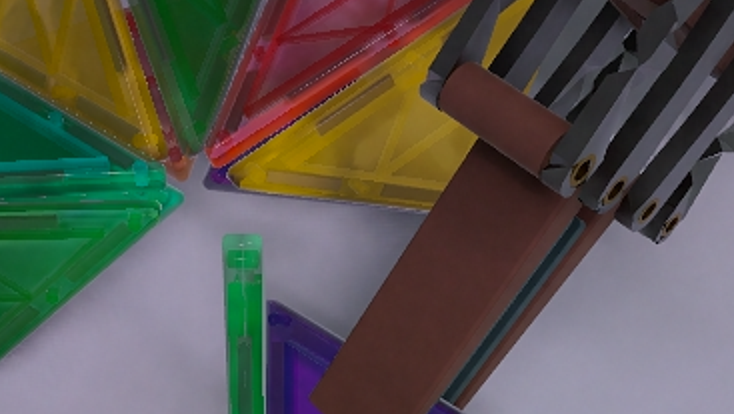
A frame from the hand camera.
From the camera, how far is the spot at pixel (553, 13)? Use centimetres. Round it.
18 centimetres
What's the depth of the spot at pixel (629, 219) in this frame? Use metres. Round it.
0.19 metres
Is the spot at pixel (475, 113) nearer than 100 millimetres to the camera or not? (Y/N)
N
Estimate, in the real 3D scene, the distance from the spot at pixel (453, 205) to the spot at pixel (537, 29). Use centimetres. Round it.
3 centimetres
